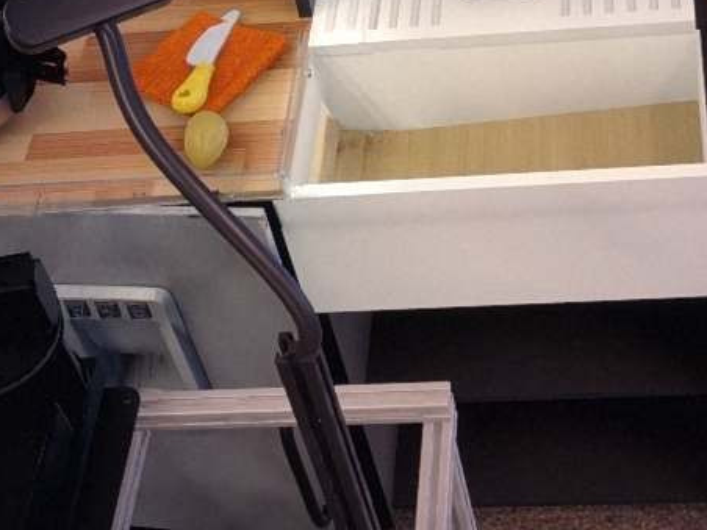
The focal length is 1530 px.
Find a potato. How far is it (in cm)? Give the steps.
Pixel: (213, 138)
Endpoints: (196, 163), (214, 112)
Size in pixels = √((214 - 196)² + (163 - 112)²) = 54 px
True size ≈ 4.3 cm
Depth = focal length · true size / size in pixels = 1530 · 4.3 / 54 = 121.8 cm
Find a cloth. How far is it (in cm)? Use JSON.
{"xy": [260, 50], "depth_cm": 125.4}
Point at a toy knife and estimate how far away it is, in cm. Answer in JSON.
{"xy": [204, 60], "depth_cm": 125.6}
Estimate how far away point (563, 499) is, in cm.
150.0
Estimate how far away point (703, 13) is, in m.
1.225
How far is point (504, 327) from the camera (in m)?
1.447
